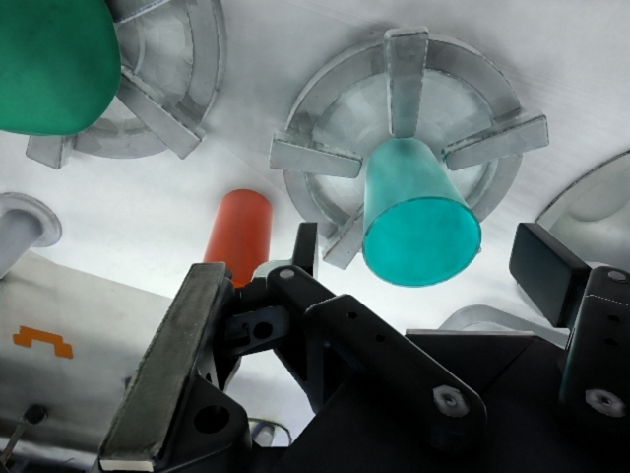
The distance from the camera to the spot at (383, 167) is 186 mm.
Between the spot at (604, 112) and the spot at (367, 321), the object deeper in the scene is the spot at (604, 112).
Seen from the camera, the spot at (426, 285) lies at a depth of 179 mm.
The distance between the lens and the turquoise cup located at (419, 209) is 214 mm.
